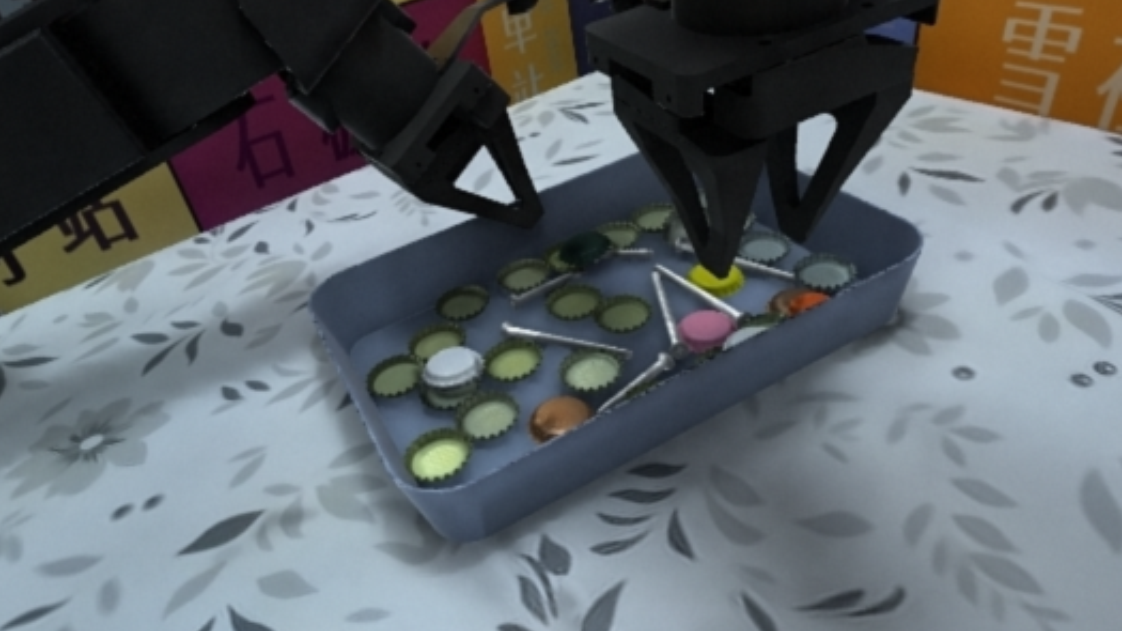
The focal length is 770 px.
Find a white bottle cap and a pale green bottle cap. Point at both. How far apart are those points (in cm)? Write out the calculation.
White bottle cap: pixel (458, 366), depth ≈ 37.8 cm
Pale green bottle cap: pixel (595, 373), depth ≈ 37.6 cm
Difference in the image plane ≈ 6.7 cm
Depth difference = 37.8 - 37.6 = 0.2 cm
Distance = √(difference in the image plane² + depth difference²) = √(6.7² + 0.2²) = 6.7 cm
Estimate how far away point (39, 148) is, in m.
0.33
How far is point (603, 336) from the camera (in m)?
0.40
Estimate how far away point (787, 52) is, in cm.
23.1
